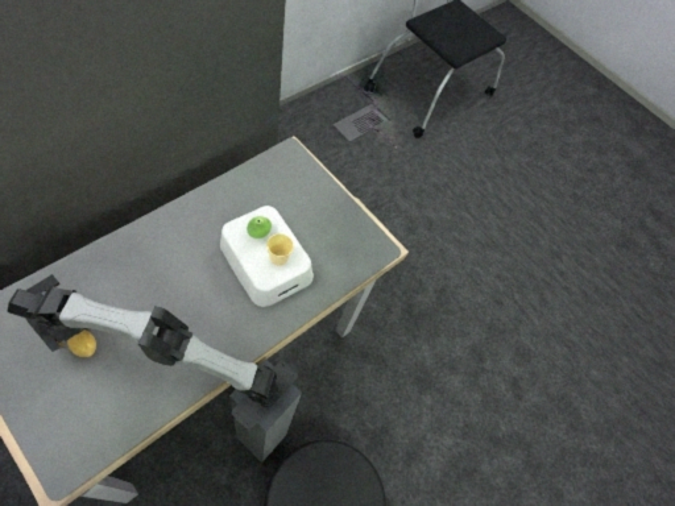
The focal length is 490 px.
- farther one between the green pear located at 261,223 and pixel 227,405: pixel 227,405
- the yellow cup located at 282,249 distance from viewpoint (centimeters): 144
- dist the green pear located at 261,223 to the yellow cup located at 282,249 (centimeters): 11
- pixel 222,439 depth value (centimeters): 199
- pixel 423,468 behind pixel 136,339 (depth) (centimeters): 103
- pixel 355,214 camera range (centimeters): 167
- more distant of pixel 322,270 / pixel 234,434: pixel 234,434
- pixel 234,434 to pixel 222,439 dist (centimeters): 5
